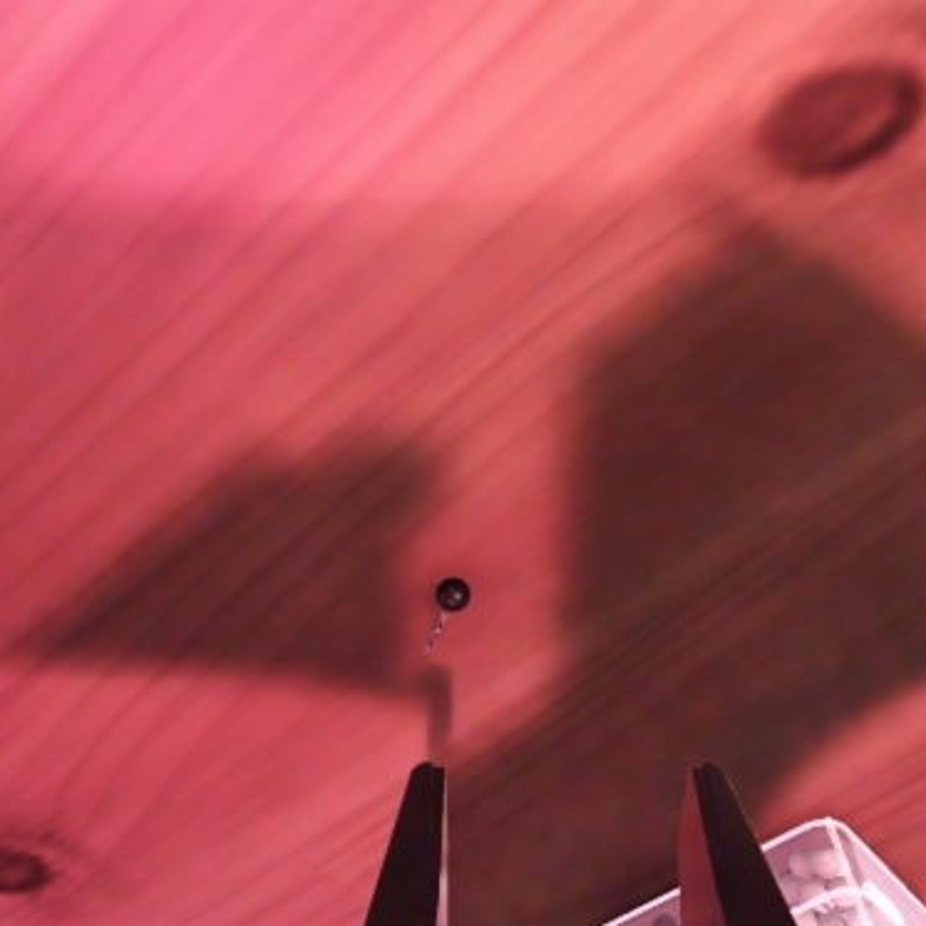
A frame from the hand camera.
**Question:** Which way is the spot at [316, 559], left or right of the gripper jaws?
**Answer:** left

**Question:** How much left-right adjustment before the fingers are lined up with the spot at [631, 3]? Give it in metres.
**Answer:** 0.006 right

**Question:** you're the gripper. is the spot at [656, 400] less than 0.07 metres from your fingertips?
**Answer:** yes

**Question:** how much further forward from the jaw tips to the spot at [631, 3]
Give it in metres.
**Answer:** 0.041

